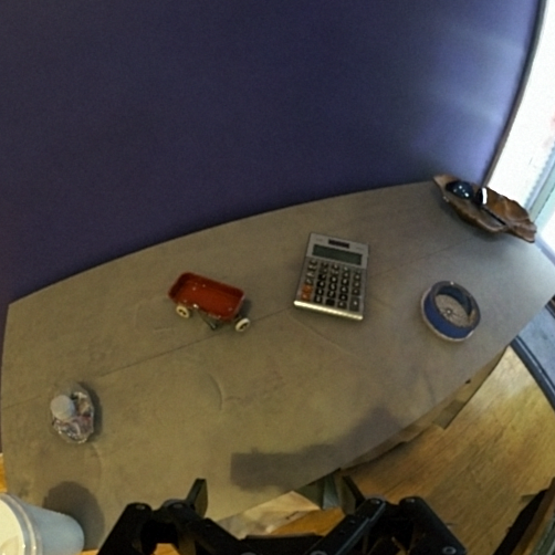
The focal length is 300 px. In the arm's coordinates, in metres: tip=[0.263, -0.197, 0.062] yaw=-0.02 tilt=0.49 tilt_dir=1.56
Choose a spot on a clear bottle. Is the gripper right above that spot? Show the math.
Clear bottle: pixel (81, 399)
Where the gripper would land: (269, 488)
Gap right in the picture ≈ -0.232 m
Gap up in the picture ≈ 0.081 m
Picture right, in the arm's axes = (cos(yaw), sin(yaw)) = (cos(-0.02), sin(-0.02)) = (1.000, -0.020)
Picture up, in the arm's axes = (-sin(yaw), cos(yaw)) = (0.020, 1.000)
Move = gap right × picture right + gap up × picture up = -0.232 × (1.000, -0.020) + 0.081 × (0.020, 1.000) = (-0.230, 0.086) m
Goal = tip + move = (0.263, -0.197) + (-0.230, 0.086) = (0.033, -0.111) m
Length of the move = √((-0.230)² + 0.086²) = 0.246 m
Lined up (within 0.02 m)? 0.246 ≥ 0.02, so no
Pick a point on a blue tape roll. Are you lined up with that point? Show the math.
Blue tape roll: pixel (447, 288)
Where the gripper would land: (269, 488)
Gap right in the picture ≈ 0.289 m
Gap up in the picture ≈ 0.261 m
Picture right, in the arm's axes = (cos(yaw), sin(yaw)) = (cos(-0.02), sin(-0.02)) = (1.000, -0.020)
Picture up, in the arm's axes = (-sin(yaw), cos(yaw)) = (0.020, 1.000)
Move = gap right × picture right + gap up × picture up = 0.289 × (1.000, -0.020) + 0.261 × (0.020, 1.000) = (0.294, 0.255) m
Goal = tip + move = (0.263, -0.197) + (0.294, 0.255) = (0.557, 0.058) m
Length of the move = √(0.294² + 0.255²) = 0.389 m
Lined up (within 0.02 m)? 0.389 ≥ 0.02, so no
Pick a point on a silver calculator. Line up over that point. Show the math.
Silver calculator: pixel (338, 278)
Where the gripper would land: (269, 488)
Gap right in the picture ≈ 0.107 m
Gap up in the picture ≈ 0.285 m
Picture right, in the arm's axes = (cos(yaw), sin(yaw)) = (cos(-0.02), sin(-0.02)) = (1.000, -0.020)
Picture up, in the arm's axes = (-sin(yaw), cos(yaw)) = (0.020, 1.000)
Move = gap right × picture right + gap up × picture up = 0.107 × (1.000, -0.020) + 0.285 × (0.020, 1.000) = (0.113, 0.283) m
Goal = tip + move = (0.263, -0.197) + (0.113, 0.283) = (0.376, 0.086) m
Length of the move = √(0.113² + 0.283²) = 0.305 m
Lined up already (within 0.02 m)? 0.305 ≥ 0.02, so no
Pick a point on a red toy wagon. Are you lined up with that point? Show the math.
Red toy wagon: pixel (213, 296)
Where the gripper would land: (269, 488)
Gap right in the picture ≈ -0.074 m
Gap up in the picture ≈ 0.241 m
Picture right, in the arm's axes = (cos(yaw), sin(yaw)) = (cos(-0.02), sin(-0.02)) = (1.000, -0.020)
Picture up, in the arm's axes = (-sin(yaw), cos(yaw)) = (0.020, 1.000)
Move = gap right × picture right + gap up × picture up = -0.074 × (1.000, -0.020) + 0.241 × (0.020, 1.000) = (-0.069, 0.242) m
Goal = tip + move = (0.263, -0.197) + (-0.069, 0.242) = (0.194, 0.045) m
Length of the move = √((-0.069)² + 0.242²) = 0.252 m
Lined up (within 0.02 m)? 0.252 ≥ 0.02, so no
